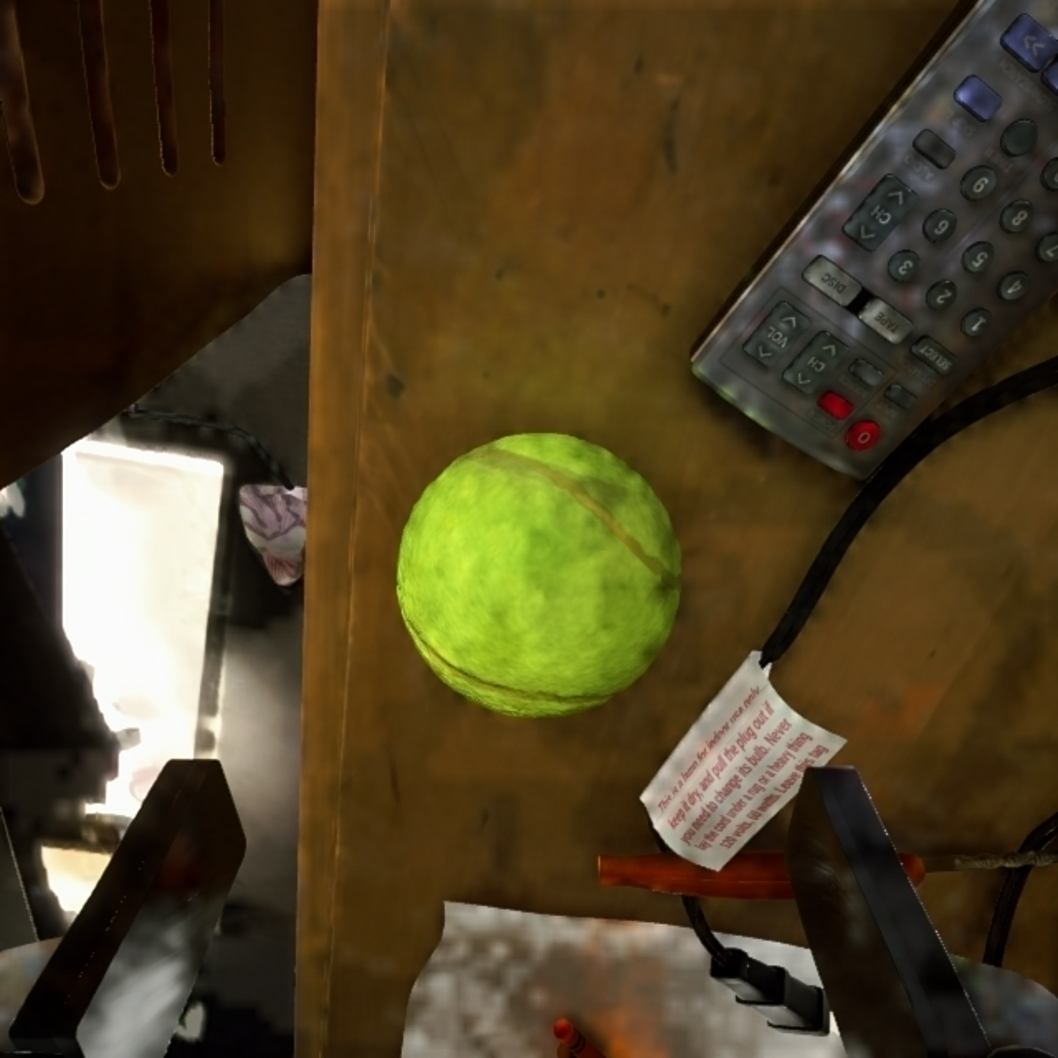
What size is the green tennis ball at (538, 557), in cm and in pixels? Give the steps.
Physical size ≈ 5.7 cm
Edges: (538, 433), (538, 717)
Size in the image = 717 - 433 = 284 px
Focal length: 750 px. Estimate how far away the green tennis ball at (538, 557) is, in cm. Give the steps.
Depth = focal length × physical size / size in the image = 750 × 5.7 / 284 = 15.1 cm
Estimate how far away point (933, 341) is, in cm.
15.3
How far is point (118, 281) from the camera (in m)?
0.322
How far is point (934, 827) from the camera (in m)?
0.253
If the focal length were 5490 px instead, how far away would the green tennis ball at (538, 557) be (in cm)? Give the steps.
Depth = focal length × physical size / size in the image = 5490 × 5.7 / 284 = 110.2 cm
